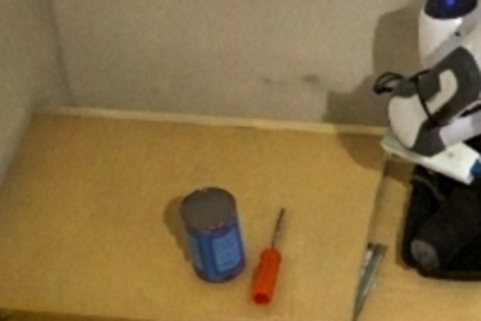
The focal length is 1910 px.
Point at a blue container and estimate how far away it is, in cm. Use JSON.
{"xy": [202, 223], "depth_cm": 253.1}
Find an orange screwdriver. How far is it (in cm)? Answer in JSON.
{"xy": [266, 257], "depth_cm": 259.5}
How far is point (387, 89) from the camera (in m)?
2.48
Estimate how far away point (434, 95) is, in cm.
223.1
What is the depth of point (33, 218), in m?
2.70
